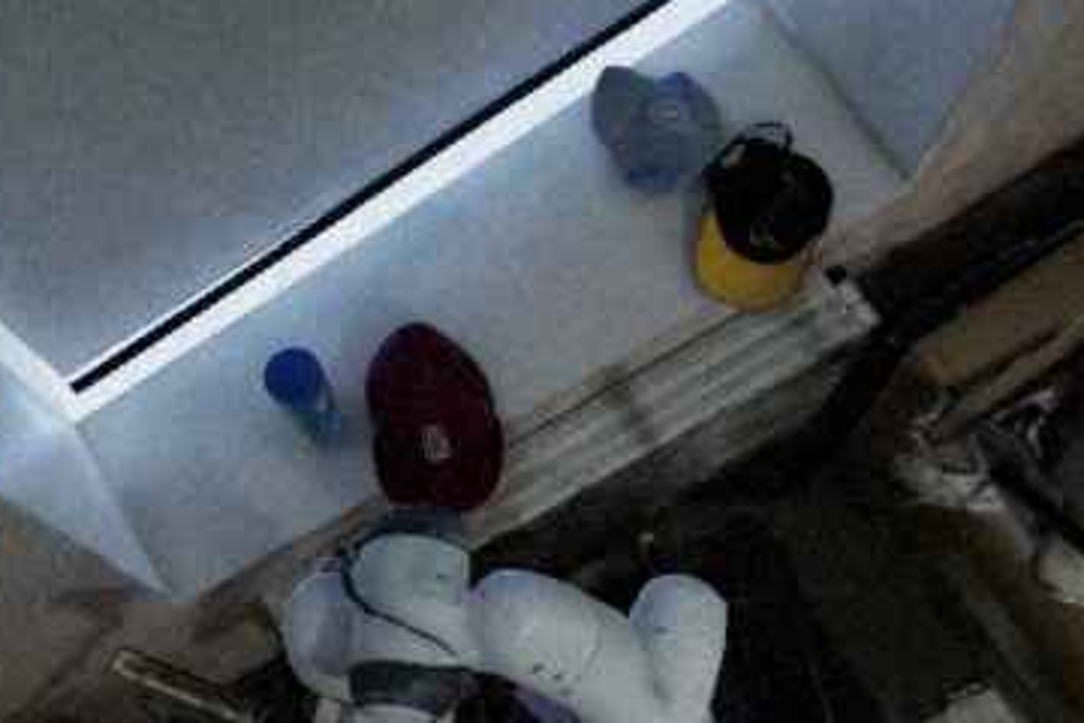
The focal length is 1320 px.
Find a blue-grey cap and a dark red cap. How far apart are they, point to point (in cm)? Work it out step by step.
Blue-grey cap: pixel (648, 131), depth: about 195.4 cm
Dark red cap: pixel (420, 408), depth: about 181.6 cm
Gap in the image plane: about 53.5 cm
Depth gap = 195.4 - 181.6 = 13.8 cm
Total distance = sqrt(gap in the image plane^2 + depth gap^2) = sqrt(53.5^2 + 13.8^2) = 55.3 cm
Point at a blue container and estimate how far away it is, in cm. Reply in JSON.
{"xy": [311, 429], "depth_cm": 182.9}
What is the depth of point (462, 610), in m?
1.256
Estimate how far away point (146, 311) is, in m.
1.901
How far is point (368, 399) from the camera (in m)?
1.862
